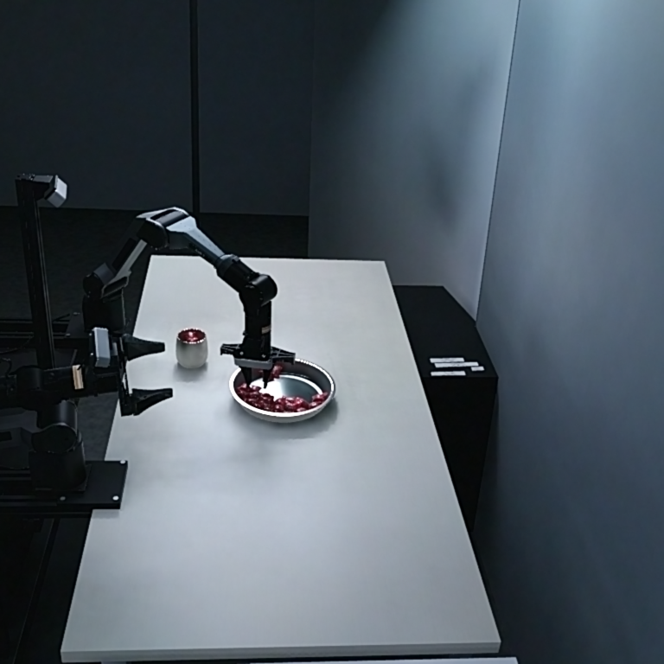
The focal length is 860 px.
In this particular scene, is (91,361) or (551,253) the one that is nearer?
(91,361)

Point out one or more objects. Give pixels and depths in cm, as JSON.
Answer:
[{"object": "small steel cup", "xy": [189, 354], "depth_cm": 196.4}]

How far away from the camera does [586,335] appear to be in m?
1.76

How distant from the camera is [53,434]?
149.7 centimetres

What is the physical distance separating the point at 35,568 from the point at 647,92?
67.68 inches

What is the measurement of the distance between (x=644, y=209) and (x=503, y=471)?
1.04 meters

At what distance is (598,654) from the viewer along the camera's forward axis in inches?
67.03

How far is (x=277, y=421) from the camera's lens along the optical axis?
5.985 ft

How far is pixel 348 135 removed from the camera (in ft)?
11.61

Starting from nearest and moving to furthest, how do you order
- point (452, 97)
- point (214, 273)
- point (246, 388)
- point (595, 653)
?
point (595, 653), point (246, 388), point (214, 273), point (452, 97)

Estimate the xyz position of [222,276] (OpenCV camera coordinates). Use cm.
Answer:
(-22.8, -11.6, 179.8)

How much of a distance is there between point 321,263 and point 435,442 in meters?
0.87

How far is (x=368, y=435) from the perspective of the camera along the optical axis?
1.82 meters

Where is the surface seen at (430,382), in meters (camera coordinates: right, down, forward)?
(0.272, 0.139, 2.372)

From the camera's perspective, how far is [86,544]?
1.49 m

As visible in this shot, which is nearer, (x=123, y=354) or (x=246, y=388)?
(x=123, y=354)

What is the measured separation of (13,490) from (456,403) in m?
1.24

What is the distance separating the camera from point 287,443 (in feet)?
5.82
